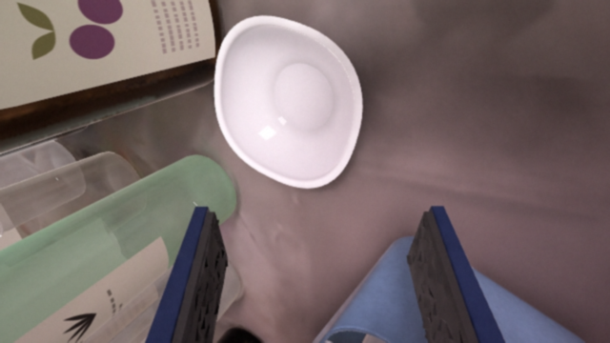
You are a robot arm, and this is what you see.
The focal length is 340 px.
Prompt: how far away is the white square bowl at x=263, y=112 from the spot at x=124, y=9
A) 21 cm B) 42 cm C) 10 cm
Response: C

Prompt: The white square bowl at x=263, y=112 nearer to the lens than the spot at x=124, y=9?
A) No B) Yes
Response: A

Prompt: Say which is nearer to the lens: the spot at x=191, y=32 or the spot at x=116, y=96.
A) the spot at x=191, y=32 B) the spot at x=116, y=96
Response: B

Prompt: Tell me the distance from the viewpoint to the spot at x=259, y=340.
A) 60 cm B) 91 cm C) 40 cm D) 26 cm
Response: C

Prompt: Is the camera closer to the spot at x=297, y=69 than to the spot at x=212, y=326?
A) Yes B) No
Response: B

Prompt: Compute the norm of the vector from the spot at x=212, y=326 to the spot at x=259, y=340.
A) 61 cm B) 34 cm C) 19 cm D) 108 cm
Response: B

